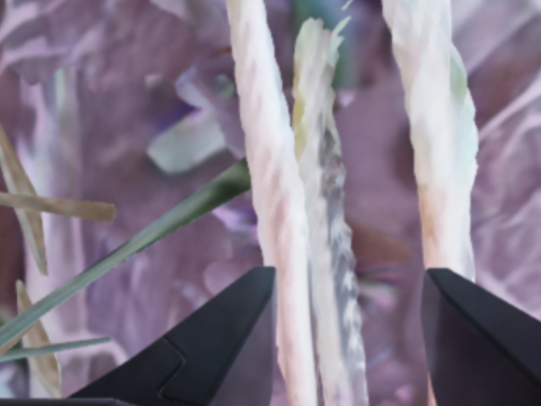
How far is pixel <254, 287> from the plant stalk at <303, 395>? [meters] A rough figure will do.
Estimated: 0.17m.
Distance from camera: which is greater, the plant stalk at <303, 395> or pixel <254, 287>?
Looks like the plant stalk at <303, 395>.
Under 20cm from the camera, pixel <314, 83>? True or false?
False
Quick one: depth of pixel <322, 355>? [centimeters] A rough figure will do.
26cm or so.
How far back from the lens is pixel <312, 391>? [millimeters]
Roughly 259mm from the viewpoint.
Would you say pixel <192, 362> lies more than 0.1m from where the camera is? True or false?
False
